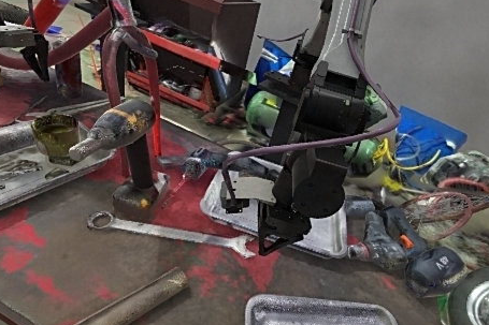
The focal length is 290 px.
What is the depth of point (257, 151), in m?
0.280
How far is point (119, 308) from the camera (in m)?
0.425
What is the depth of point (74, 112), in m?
0.810
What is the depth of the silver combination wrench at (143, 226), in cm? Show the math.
Physical span ≈ 30.8 cm
Edge pixels: (87, 216), (244, 245)
Span in pixels = √((244 − 87)² + (245 − 216)²) = 160 px
Distance = focal length × physical span / span in pixels = 290 × 30.8 / 160 = 55.8 cm
